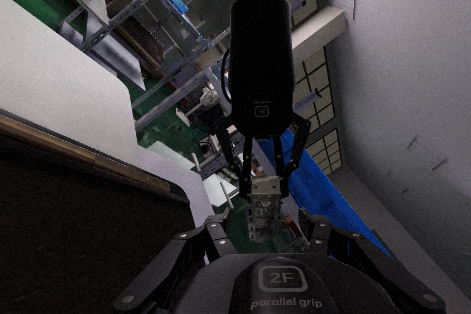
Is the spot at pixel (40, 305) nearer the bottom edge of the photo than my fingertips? yes
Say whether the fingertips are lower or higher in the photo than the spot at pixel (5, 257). higher
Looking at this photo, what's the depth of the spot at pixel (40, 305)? approximately 20.3 cm
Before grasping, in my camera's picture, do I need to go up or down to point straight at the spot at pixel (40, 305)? down
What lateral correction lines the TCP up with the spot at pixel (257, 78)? 0.7 cm left
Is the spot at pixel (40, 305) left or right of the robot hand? left
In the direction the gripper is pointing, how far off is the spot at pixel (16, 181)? approximately 6.0 cm
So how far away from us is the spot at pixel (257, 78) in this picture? approximately 21.1 cm
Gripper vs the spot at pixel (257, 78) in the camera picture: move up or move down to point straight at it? up
